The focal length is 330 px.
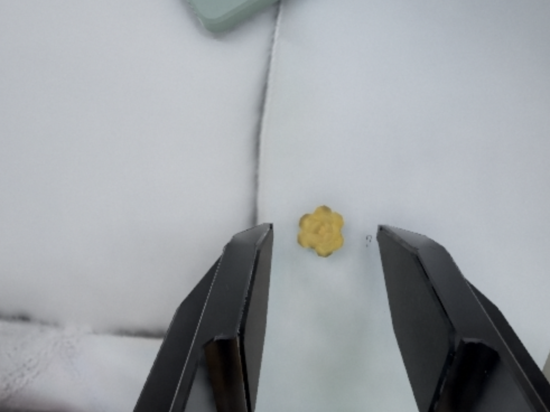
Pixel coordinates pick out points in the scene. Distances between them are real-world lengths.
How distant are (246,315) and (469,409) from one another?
0.044 metres

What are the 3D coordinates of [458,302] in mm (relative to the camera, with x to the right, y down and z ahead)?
(34, 18, 59)

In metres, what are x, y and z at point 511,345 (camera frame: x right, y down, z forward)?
(0.044, 0.026, 0.058)

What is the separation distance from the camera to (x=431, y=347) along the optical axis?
62mm

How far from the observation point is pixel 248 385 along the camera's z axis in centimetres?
6.4

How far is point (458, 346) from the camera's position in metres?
0.054

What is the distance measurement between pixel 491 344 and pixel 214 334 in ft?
0.148

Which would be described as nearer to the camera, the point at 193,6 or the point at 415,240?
the point at 415,240

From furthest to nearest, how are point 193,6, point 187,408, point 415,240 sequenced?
point 193,6 > point 415,240 > point 187,408

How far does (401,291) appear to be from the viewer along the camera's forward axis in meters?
0.080

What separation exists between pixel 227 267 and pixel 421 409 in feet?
0.165

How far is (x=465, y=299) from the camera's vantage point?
60 mm

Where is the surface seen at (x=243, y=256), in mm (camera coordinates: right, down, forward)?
(-6, 11, 74)

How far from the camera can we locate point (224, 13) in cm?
11.3

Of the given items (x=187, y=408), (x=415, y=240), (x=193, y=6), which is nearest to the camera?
(x=187, y=408)

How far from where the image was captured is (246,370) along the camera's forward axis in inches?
2.42

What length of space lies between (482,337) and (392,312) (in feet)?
0.120

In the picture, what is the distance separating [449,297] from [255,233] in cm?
5.0

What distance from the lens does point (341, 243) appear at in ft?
0.368

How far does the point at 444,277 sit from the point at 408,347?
2.2 centimetres

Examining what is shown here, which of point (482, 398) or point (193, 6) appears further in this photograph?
point (193, 6)

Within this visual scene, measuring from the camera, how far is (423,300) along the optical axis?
66 mm
